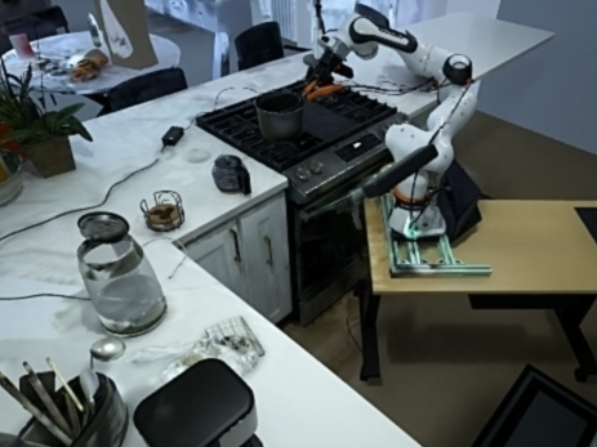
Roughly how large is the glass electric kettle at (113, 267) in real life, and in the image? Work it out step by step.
Actual size ≈ 30.9 cm
Opposite edges: (88, 212), (142, 328)
Size in pixels = √((142 − 88)² + (328 − 212)²) = 128 px
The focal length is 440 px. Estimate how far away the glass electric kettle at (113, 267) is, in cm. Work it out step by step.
Distance from the camera = focal length × actual size / size in pixels = 440 × 30.9 / 128 = 106.2 cm
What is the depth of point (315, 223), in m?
1.848
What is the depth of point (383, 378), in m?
2.092
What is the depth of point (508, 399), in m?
2.038
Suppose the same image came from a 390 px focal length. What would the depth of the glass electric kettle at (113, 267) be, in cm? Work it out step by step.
Distance from the camera = focal length × actual size / size in pixels = 390 × 30.9 / 128 = 94.1 cm
